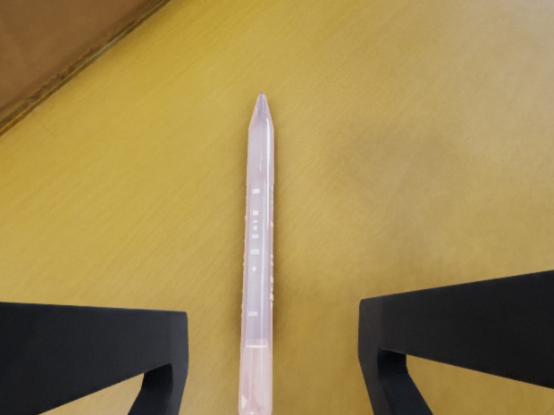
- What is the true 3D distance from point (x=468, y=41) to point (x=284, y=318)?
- 17.0 centimetres.
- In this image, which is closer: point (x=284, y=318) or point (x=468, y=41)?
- Point (x=284, y=318).
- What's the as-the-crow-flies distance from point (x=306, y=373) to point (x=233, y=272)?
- 4.5 centimetres.
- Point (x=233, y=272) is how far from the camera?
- 14.2 centimetres.
